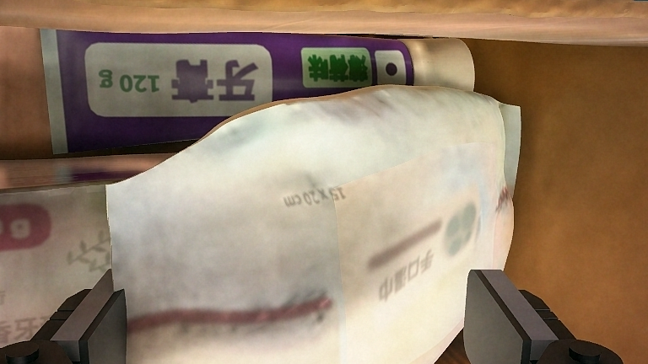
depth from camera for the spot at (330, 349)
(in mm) 156 mm.
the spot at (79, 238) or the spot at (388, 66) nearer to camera The spot at (79, 238).
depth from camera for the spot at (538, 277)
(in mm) 246 mm.
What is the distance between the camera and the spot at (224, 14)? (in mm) 104 mm.
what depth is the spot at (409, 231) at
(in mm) 174 mm.
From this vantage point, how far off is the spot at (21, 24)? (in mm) 132 mm.
